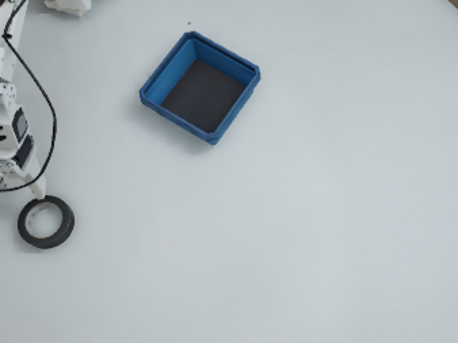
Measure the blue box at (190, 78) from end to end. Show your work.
True span ≈ 11.6 cm
Opposite edges: (162, 59), (239, 111)
Apparent span = √((239 − 162)² + (111 − 59)²) = 93 px
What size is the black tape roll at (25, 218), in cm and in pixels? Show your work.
True span ≈ 6.2 cm
Opposite edges: (27, 204), (64, 241)
Apparent span = √((64 − 27)² + (241 − 204)²) = 52 px
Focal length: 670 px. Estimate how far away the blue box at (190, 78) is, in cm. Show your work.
Distance = focal length × true span ÷ apparent span = 670 × 11.6 ÷ 93 = 83.6 cm
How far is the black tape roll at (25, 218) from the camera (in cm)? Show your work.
Distance = focal length × true span ÷ apparent span = 670 × 6.2 ÷ 52 = 79.9 cm
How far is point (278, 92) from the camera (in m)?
0.871
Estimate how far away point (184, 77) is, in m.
0.868
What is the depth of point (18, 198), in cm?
79.5
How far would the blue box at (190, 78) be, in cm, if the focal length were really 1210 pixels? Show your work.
Distance = focal length × true span ÷ apparent span = 1210 × 11.6 ÷ 93 = 150.9 cm
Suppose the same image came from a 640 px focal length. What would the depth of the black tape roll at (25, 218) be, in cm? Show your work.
Distance = focal length × true span ÷ apparent span = 640 × 6.2 ÷ 52 = 76.3 cm
